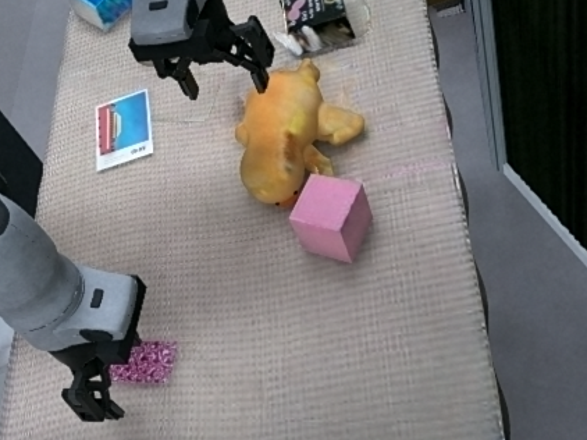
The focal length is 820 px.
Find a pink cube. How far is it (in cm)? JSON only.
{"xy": [315, 220], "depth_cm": 98.0}
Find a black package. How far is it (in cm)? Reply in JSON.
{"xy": [315, 22], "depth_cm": 120.1}
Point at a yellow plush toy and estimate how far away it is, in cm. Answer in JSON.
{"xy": [287, 100], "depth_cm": 107.1}
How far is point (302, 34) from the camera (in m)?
1.21
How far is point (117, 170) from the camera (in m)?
1.25
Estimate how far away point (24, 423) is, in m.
1.06
